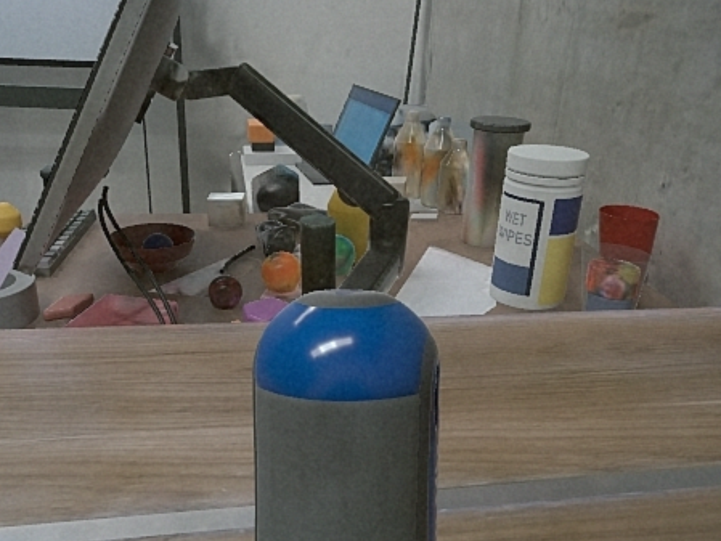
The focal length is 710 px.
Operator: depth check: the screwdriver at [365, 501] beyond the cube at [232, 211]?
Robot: No
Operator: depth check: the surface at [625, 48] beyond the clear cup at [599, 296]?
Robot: Yes
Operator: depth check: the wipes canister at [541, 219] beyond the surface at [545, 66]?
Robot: No
